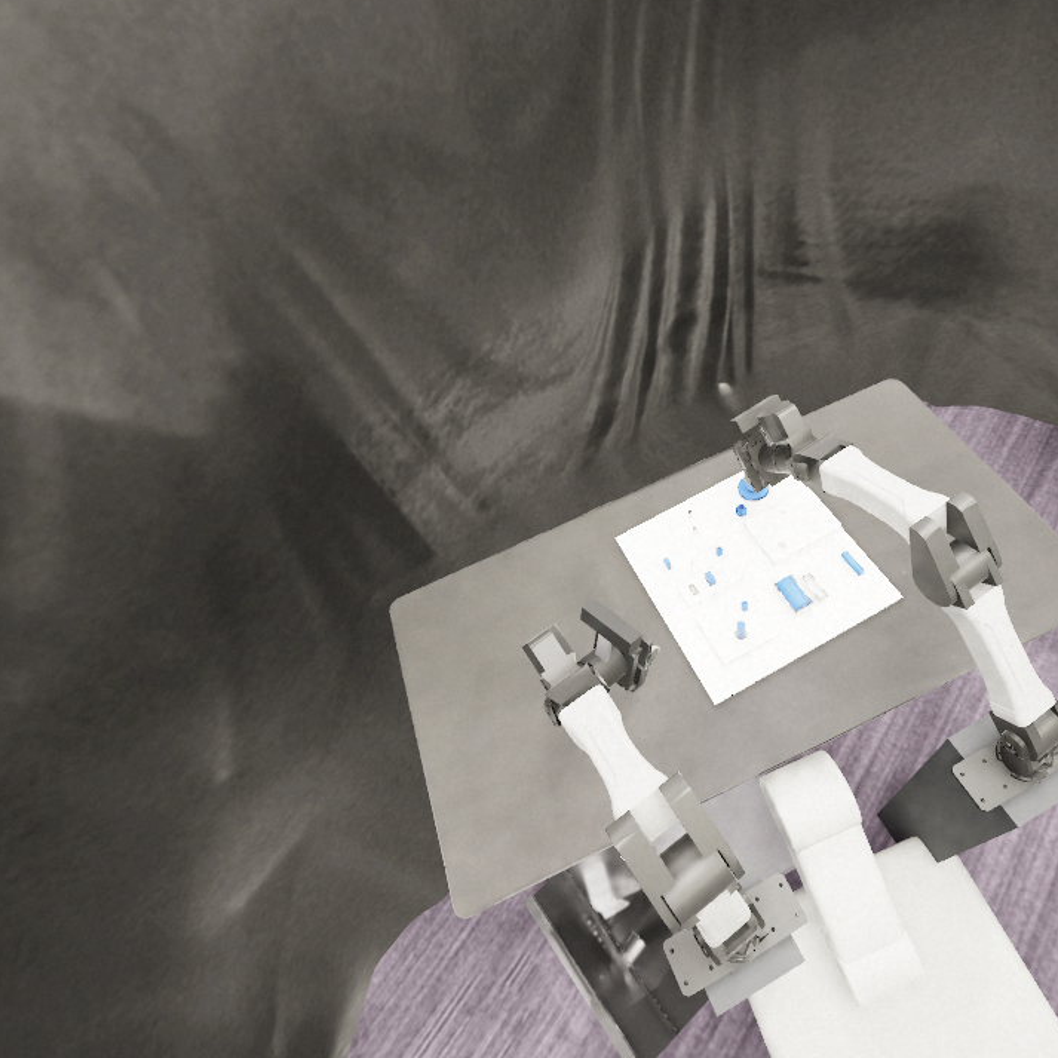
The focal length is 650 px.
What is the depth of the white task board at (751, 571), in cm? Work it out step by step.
Real span ≈ 38.0 cm
Opposite edges: (665, 621), (838, 522)
Span in pixels = √((838 − 665)² + (621 − 522)²) = 199 px
Depth = focal length × real span ÷ span in pixels = 650 × 38.0 ÷ 199 = 124.1 cm
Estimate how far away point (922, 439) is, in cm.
133.6
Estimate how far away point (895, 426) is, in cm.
136.6
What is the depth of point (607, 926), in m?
1.487
